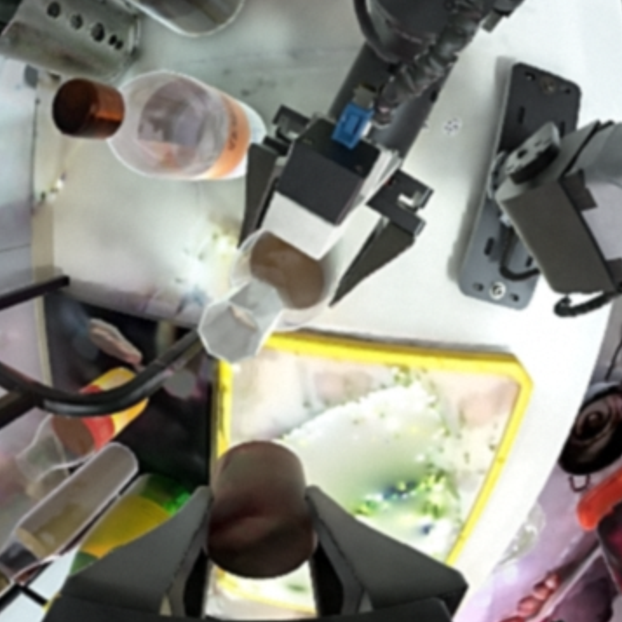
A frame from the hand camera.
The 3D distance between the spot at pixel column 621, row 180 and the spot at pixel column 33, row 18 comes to 37.0 cm.
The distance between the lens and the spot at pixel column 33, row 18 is 18.1 cm.
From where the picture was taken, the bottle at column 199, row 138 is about 20.0 cm away.
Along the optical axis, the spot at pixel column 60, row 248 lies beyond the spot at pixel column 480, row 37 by 13.0 cm.
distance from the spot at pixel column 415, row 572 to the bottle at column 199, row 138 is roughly 21.4 cm
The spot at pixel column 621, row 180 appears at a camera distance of 12.7 cm.
